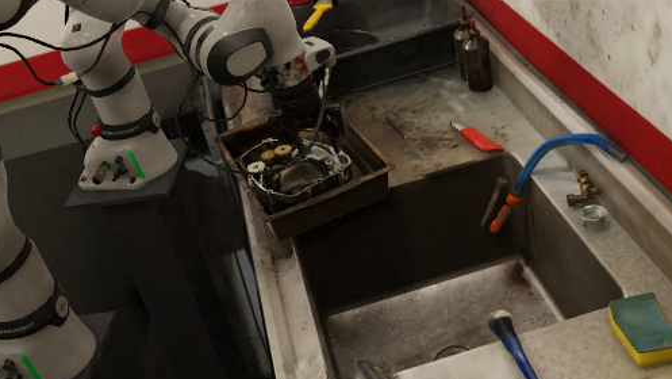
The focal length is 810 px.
need distance the blue brush located at [507, 337] to pixel [372, 150]
I need it in metres. Digits only. 0.55
Camera-to-blue hose located at [613, 149] range? I need it in metres. Digits only. 1.43
How far is the dark grey wire brush located at [367, 367] from where the picture was taken? I need it in metres. Digits only. 1.28
I'd like the distance from the camera to the rusty tray located at [365, 190]. I need it in metres. Digits only. 1.62
